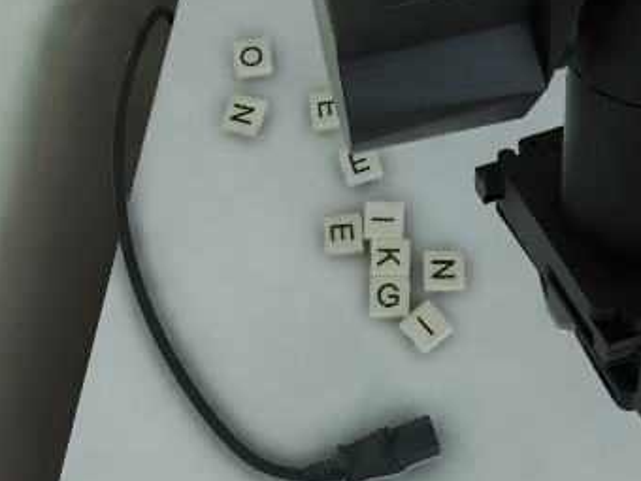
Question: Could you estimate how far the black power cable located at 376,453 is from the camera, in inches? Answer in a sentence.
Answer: The camera is 17.3 in from the black power cable located at 376,453.

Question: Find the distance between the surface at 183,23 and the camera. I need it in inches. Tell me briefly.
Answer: 20.9 in, roughly.

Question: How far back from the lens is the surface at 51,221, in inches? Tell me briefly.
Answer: 23.9 in.

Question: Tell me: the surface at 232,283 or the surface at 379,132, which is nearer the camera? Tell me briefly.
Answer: Closer: the surface at 379,132

